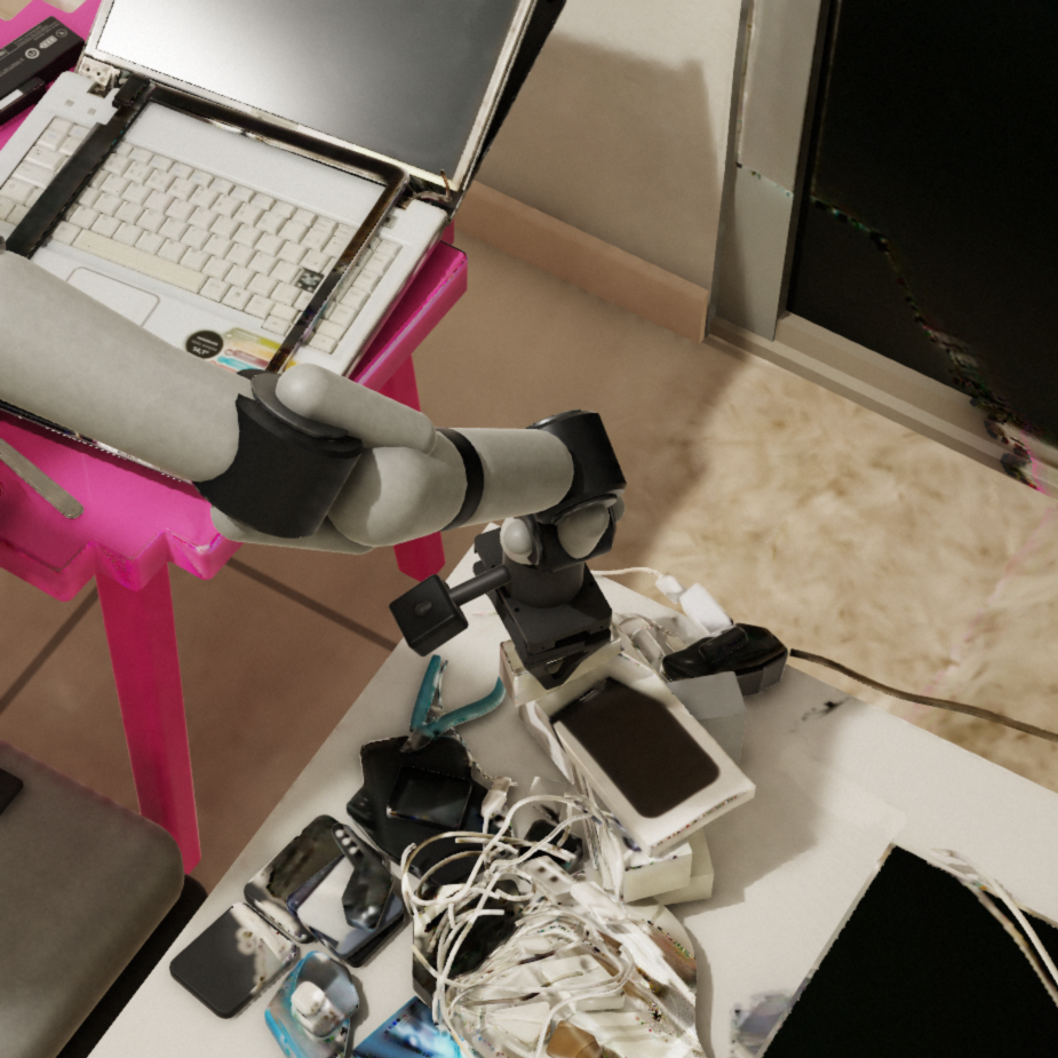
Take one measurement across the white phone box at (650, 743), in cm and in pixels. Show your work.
Actual size ≈ 9.2 cm
Edges: (593, 788), (690, 713)
Apparent size = √((690 - 593)² + (788 - 713)²) = 123 px
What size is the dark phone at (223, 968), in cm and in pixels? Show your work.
Actual size ≈ 7.7 cm
Edges: (194, 996), (272, 924)
Apparent size = √((272 - 194)² + (996 - 924)²) = 106 px
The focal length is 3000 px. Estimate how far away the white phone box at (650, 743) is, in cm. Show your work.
Distance from the camera = focal length · actual size / apparent size = 3000 · 9.2 / 123 = 224.4 cm
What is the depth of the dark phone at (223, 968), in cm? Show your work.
Distance from the camera = focal length · actual size / apparent size = 3000 · 7.7 / 106 = 217.9 cm
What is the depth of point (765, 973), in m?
2.140
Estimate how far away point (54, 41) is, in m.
2.403
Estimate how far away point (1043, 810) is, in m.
2.229
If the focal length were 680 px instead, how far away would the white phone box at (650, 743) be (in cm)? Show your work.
Distance from the camera = focal length · actual size / apparent size = 680 · 9.2 / 123 = 50.9 cm
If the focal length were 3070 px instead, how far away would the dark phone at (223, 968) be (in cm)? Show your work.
Distance from the camera = focal length · actual size / apparent size = 3070 · 7.7 / 106 = 223.0 cm
